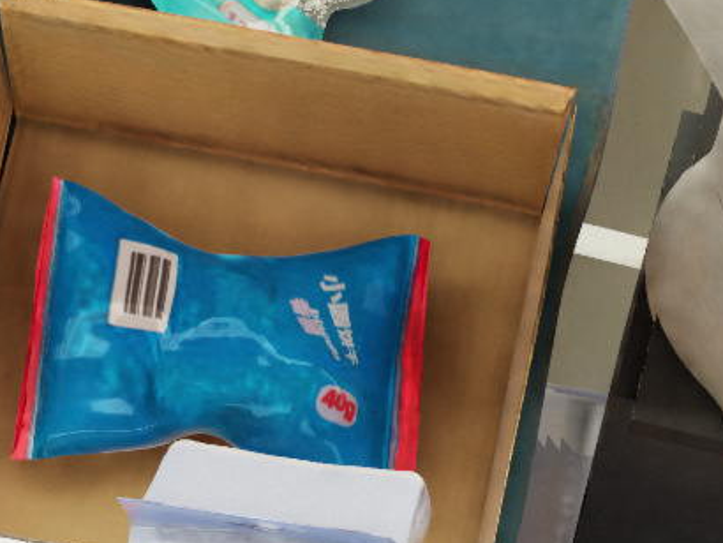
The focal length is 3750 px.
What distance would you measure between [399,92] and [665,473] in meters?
0.26

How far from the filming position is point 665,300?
1640mm

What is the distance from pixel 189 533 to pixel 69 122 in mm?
340

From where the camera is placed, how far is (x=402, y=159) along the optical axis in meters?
1.66

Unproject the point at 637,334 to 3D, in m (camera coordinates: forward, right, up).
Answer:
(1.670, 0.123, -0.028)

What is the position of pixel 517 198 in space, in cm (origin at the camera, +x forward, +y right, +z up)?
(166.8, 6.9, 3.3)

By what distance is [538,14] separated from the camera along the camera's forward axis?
1716 millimetres

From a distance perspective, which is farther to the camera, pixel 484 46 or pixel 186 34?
pixel 484 46

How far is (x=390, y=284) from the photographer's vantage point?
5.352 ft

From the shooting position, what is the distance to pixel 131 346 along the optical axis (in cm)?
160.2

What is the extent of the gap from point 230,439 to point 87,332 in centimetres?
7.7

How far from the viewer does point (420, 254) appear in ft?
5.38

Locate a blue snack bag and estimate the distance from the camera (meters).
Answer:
(277,388), 1.599 meters

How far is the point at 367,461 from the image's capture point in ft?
5.29

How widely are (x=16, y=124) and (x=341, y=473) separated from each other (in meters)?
0.34

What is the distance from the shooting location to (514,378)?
161.9 centimetres
